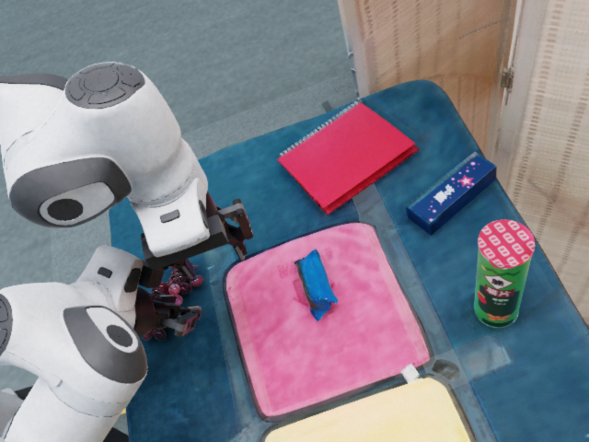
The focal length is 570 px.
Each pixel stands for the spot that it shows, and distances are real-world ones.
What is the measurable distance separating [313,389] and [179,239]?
1.274 ft

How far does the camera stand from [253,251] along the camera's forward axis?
3.390 feet

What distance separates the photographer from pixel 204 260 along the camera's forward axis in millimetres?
1045

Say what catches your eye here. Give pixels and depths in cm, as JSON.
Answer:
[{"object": "yellow mat", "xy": [257, 427], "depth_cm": 85.4}, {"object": "red spiral notebook", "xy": [346, 162], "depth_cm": 107.2}, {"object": "blue snack bar", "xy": [313, 293], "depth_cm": 91.3}, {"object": "green chips can", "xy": [498, 308], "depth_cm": 80.6}, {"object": "dark blue long box", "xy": [463, 182], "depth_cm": 97.9}]

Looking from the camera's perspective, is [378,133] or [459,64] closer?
[378,133]

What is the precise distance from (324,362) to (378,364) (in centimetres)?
8.4

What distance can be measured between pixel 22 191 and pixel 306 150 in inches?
26.18

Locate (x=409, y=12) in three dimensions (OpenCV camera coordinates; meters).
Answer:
(0.237, -0.431, 1.170)

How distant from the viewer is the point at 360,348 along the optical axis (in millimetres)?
885

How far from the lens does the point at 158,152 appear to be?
0.56m

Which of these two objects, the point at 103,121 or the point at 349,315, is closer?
the point at 103,121

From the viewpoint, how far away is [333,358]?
0.89 m

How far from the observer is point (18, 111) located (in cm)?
56.9

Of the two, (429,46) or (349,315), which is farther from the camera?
(429,46)

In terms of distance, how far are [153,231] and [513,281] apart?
1.512ft

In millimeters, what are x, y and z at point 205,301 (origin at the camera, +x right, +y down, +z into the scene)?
(-156, 142, 996)

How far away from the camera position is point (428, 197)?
0.98 meters

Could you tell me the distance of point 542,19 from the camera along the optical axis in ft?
2.80
